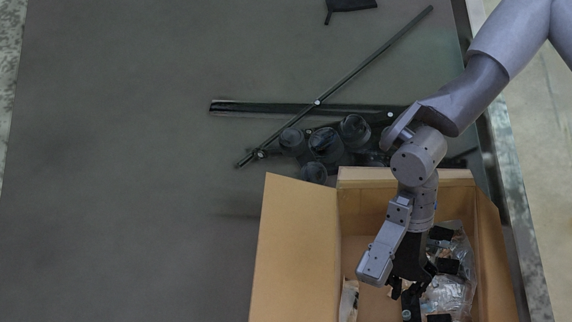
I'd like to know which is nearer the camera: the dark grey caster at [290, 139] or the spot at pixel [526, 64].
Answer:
The spot at pixel [526, 64]
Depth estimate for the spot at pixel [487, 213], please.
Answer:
6.4 ft
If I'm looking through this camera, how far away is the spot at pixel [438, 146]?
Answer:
5.5 ft
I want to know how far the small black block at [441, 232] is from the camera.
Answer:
6.7 ft
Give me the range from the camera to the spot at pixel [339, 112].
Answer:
7.5 ft
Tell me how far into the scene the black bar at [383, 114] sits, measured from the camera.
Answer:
7.5 ft
